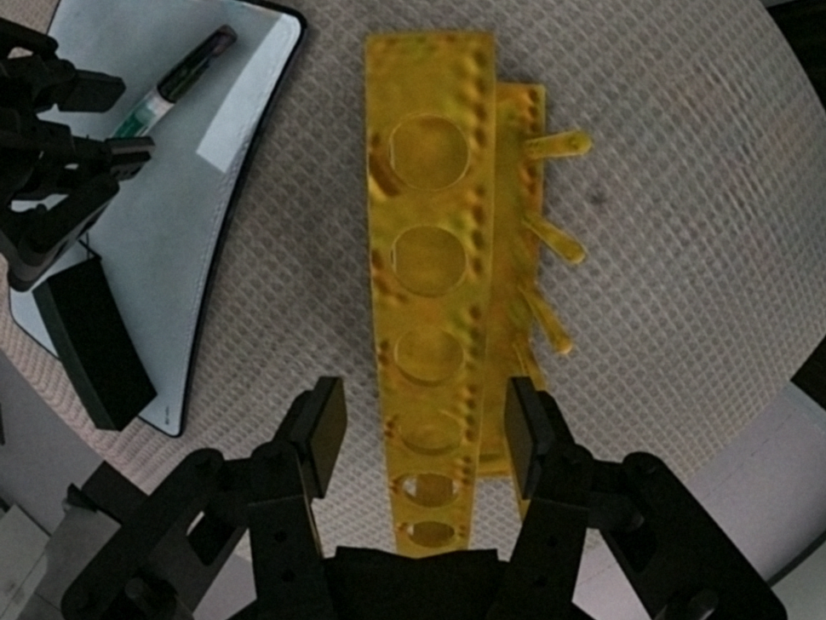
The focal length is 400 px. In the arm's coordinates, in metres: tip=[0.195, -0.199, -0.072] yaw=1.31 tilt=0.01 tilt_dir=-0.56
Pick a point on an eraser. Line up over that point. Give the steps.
Eraser: pixel (77, 298)
Going straight down, the gripper lands at: (424, 399)
Error right in the image ≈ -0.216 m
Error up in the image ≈ 0.022 m
Image right, in the arm's axes = (cos(yaw), sin(yaw)) = (cos(1.31), sin(1.31)) = (0.258, 0.966)
Image up, in the arm's axes = (-sin(yaw), cos(yaw)) = (-0.966, 0.258)
Move = error right × image right + error up × image up = -0.216 × (0.258, 0.966) + 0.022 × (-0.966, 0.258) = (-0.077, -0.203) m
New position = tip + move = (0.195, -0.199) + (-0.077, -0.203) = (0.118, -0.402) m
Length of the move = √((-0.077)² + (-0.203)²) = 0.217 m
Lined up before the move (within 0.02 m)? 0.217 ≥ 0.02, so no
